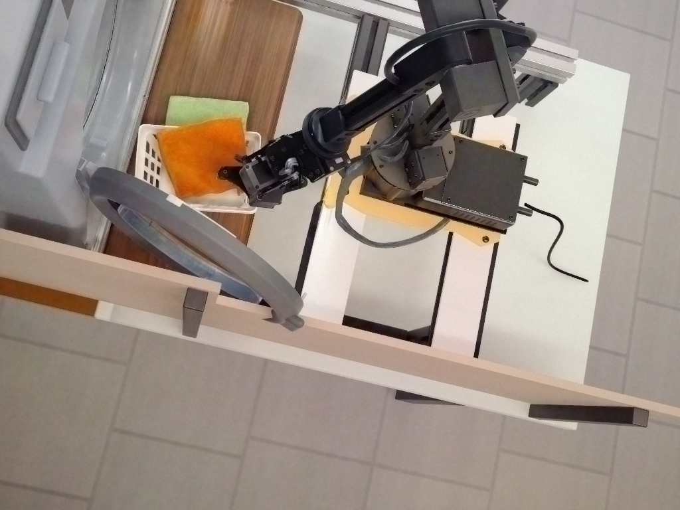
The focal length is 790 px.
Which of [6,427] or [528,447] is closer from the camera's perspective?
[6,427]

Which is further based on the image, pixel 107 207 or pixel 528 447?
pixel 528 447

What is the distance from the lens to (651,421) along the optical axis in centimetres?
203.7

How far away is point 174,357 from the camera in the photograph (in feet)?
6.007

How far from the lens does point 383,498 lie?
1.870 metres

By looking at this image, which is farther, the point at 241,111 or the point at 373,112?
the point at 241,111

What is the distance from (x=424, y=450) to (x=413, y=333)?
2.991ft

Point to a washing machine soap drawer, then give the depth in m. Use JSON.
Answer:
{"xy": [43, 87], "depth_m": 0.586}

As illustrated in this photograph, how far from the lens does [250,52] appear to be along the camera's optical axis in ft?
3.532

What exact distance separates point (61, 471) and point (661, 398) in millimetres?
1489

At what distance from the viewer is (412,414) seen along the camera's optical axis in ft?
6.292

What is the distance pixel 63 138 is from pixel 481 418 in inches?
59.11

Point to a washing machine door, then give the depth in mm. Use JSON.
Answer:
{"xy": [182, 240], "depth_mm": 827}

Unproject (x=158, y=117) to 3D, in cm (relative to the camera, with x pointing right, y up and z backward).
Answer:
(-23.8, 18.1, -103.6)

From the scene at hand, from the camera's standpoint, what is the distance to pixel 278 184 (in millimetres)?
818

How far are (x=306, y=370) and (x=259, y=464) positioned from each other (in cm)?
24.1

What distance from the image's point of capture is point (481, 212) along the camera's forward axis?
93.2 cm

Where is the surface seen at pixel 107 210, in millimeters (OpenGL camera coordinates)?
(-241, 46, -818)

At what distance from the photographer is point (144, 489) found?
69.67 inches
